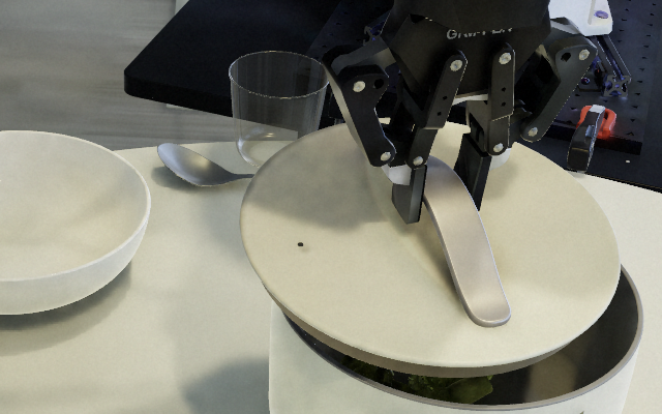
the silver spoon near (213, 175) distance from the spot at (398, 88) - 15.3in
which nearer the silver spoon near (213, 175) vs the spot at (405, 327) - the spot at (405, 327)
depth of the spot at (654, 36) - 52.1in
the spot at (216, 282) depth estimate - 37.0in
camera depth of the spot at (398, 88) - 26.9in
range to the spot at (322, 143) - 30.7in
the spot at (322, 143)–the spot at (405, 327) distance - 6.0in
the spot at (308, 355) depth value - 27.5in
